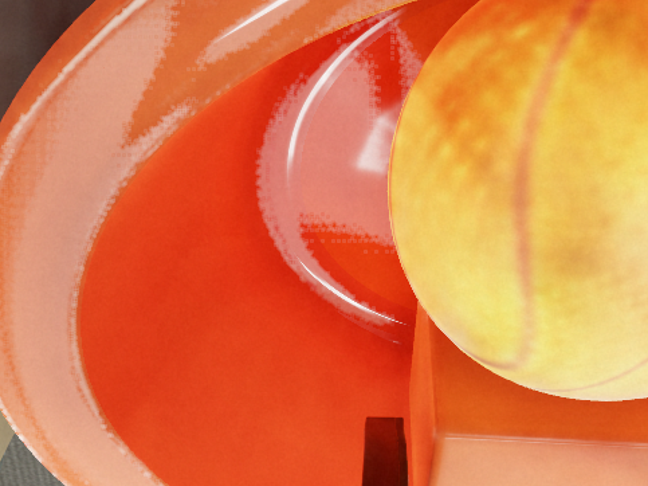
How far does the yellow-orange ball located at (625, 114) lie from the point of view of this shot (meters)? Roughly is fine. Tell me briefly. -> Seen from the camera, the yellow-orange ball located at (625, 114) lies at a depth of 0.10m.
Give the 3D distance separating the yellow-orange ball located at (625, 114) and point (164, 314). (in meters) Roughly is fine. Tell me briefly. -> distance from the yellow-orange ball located at (625, 114) to point (164, 314) is roughly 0.09m
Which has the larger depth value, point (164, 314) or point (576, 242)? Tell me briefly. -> Between point (164, 314) and point (576, 242), the one lying at greater depth is point (164, 314).
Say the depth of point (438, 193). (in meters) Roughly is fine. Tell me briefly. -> Point (438, 193) has a depth from the camera of 0.12m.
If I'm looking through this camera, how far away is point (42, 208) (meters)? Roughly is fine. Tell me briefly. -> The distance from the camera to point (42, 208) is 0.12m.
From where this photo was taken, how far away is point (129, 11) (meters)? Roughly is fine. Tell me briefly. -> The camera is separated from point (129, 11) by 0.10m.
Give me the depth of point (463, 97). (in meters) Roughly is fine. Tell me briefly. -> From the viewpoint of this photo, point (463, 97) is 0.12m away.
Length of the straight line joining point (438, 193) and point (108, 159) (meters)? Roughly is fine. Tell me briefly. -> The direct distance between point (438, 193) and point (108, 159) works out to 0.04m.
